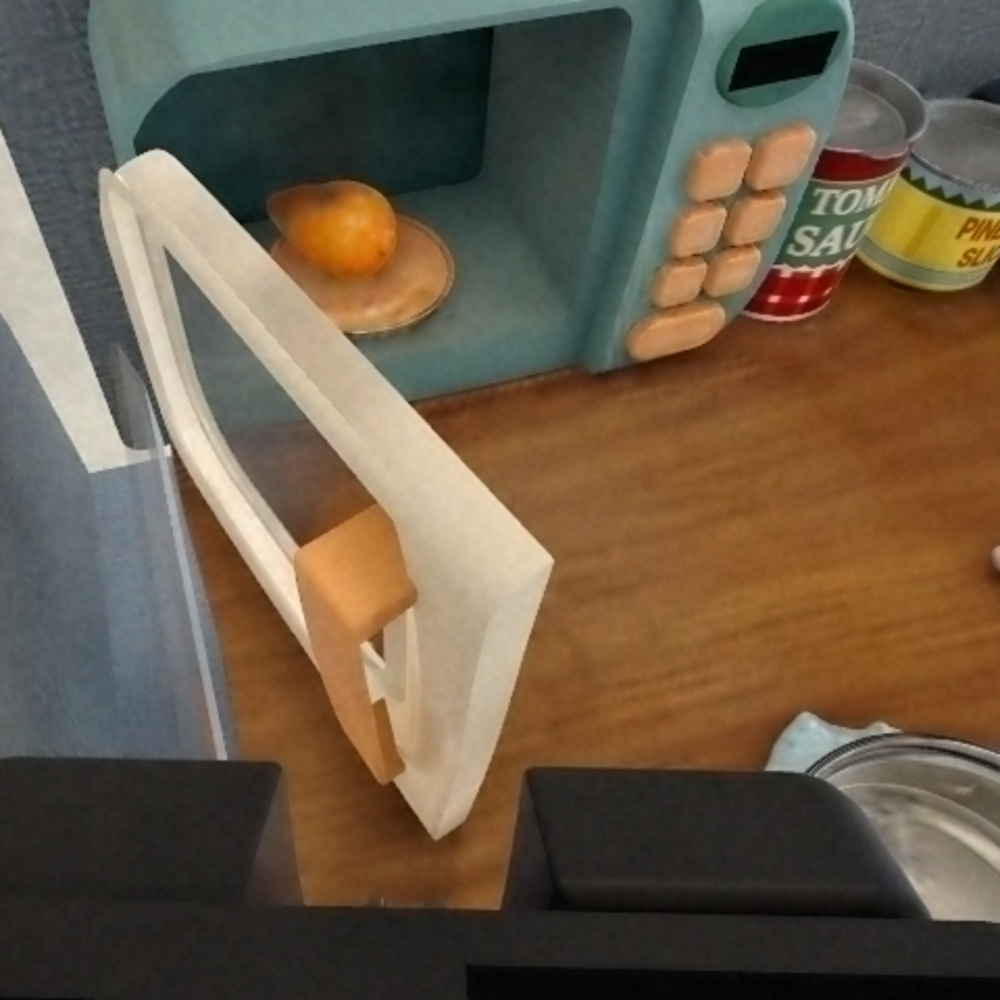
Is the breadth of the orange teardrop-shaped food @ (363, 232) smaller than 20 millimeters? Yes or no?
No
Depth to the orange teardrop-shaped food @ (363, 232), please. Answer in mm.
About 302 millimeters
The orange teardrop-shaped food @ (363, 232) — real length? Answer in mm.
About 45 millimeters
